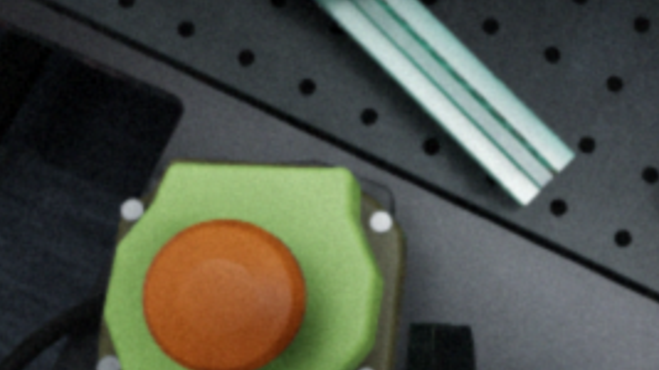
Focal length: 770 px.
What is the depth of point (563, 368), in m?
0.279
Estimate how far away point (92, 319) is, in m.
0.268
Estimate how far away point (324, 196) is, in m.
0.226
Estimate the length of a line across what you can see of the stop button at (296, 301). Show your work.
Physical size ≈ 8.6 cm
Endpoints: (109, 285), (401, 310)
Size in the image = sqrt((401 - 109)^2 + (310 - 285)^2) = 293 px
